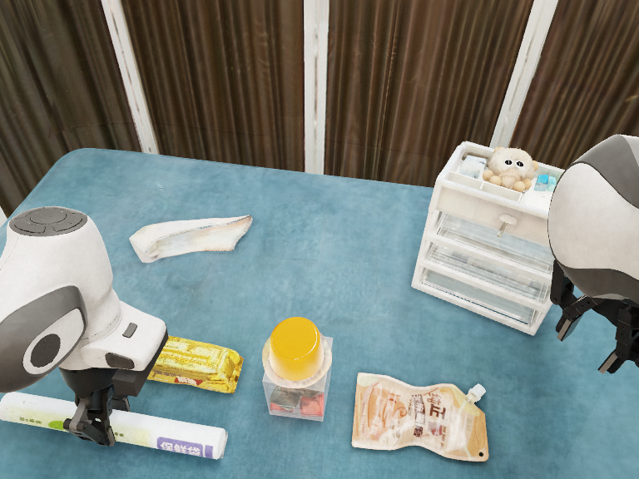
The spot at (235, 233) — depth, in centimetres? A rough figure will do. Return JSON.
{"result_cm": 101}

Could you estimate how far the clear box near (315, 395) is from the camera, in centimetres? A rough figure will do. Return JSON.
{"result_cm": 69}

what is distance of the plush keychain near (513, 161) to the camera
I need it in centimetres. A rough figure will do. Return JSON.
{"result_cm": 79}

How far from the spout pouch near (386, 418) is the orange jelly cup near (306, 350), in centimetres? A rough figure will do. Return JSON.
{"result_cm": 19}

